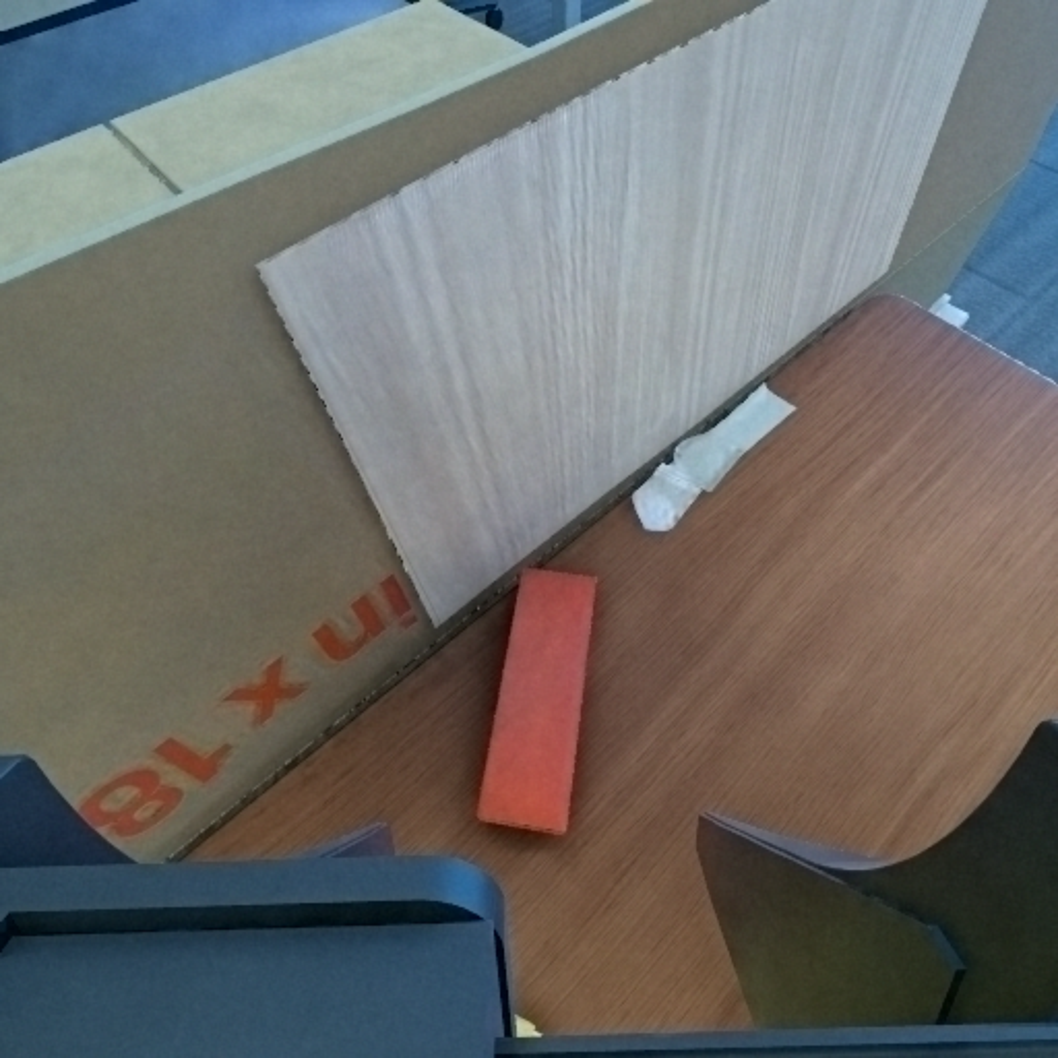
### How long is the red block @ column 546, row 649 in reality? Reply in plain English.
Lengthwise, the red block @ column 546, row 649 comes in at around 0.087 m.

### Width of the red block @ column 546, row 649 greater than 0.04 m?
No

